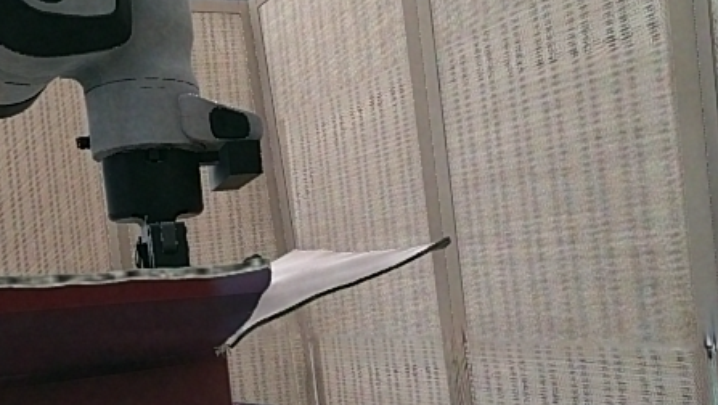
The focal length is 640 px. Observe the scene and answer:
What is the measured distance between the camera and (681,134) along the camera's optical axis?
105.5cm

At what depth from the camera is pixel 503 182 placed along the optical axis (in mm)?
1293

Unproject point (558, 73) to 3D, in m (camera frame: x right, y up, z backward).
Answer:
(0.333, 0.211, -1.198)

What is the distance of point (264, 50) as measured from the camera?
186.6 cm

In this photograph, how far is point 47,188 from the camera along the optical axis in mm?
1613

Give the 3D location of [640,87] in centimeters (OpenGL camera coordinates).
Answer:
(43.0, 16.8, -110.0)

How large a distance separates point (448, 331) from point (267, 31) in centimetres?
98.5

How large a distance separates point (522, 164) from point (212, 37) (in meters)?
1.007

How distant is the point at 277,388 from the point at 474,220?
0.800m

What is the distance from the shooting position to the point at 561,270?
1217 mm

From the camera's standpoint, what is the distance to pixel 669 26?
106.5cm

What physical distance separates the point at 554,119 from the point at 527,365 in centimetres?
46.9

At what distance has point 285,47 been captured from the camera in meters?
1.792

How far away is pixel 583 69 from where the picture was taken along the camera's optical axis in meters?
1.165

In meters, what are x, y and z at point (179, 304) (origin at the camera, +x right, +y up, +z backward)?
(-0.066, -0.037, -0.223)

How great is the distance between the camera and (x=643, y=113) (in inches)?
43.27
